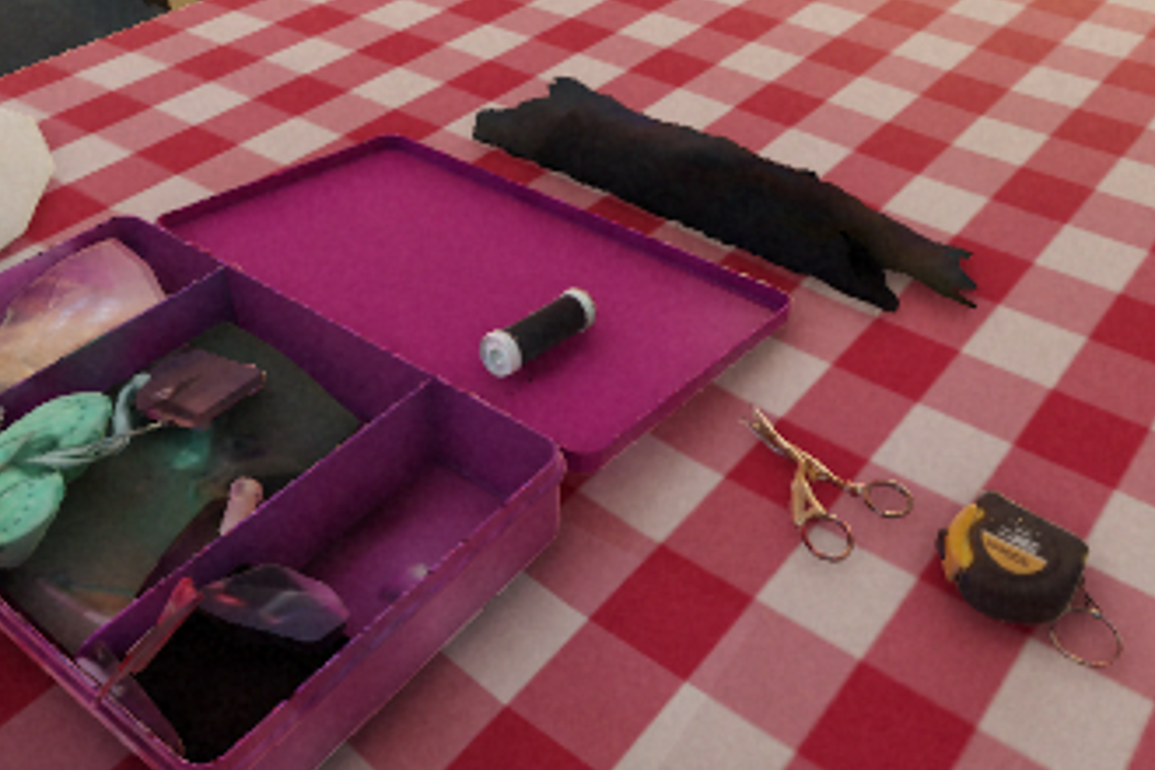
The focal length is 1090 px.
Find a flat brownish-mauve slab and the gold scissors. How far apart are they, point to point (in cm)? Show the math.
Flat brownish-mauve slab: at (201, 390), depth: about 44.8 cm
Gold scissors: at (768, 435), depth: about 47.5 cm
Difference across the image: about 23.8 cm
Depth difference = 47.5 - 44.8 = 2.7 cm
Total distance = sqrt(difference across the image^2 + depth difference^2) = sqrt(23.8^2 + 2.7^2) = 24.0 cm
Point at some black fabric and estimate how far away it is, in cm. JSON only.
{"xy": [768, 190], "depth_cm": 60.1}
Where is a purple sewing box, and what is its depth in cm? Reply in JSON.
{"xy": [362, 225], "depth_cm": 59.0}
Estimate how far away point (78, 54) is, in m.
0.797
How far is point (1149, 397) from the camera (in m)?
0.495
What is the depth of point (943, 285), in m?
0.553
